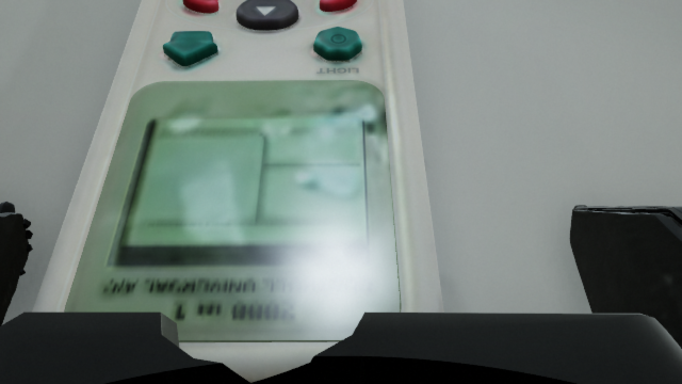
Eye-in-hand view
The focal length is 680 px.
8.8 inches — is pixel (140, 161) closer than that to the camera?
yes
Please tell me the depth of pixel (285, 6) as seen from the camera. No need to be exact.
5 inches
How far is pixel (636, 268) from me, looking through this camera? No need to be exact.
3 inches
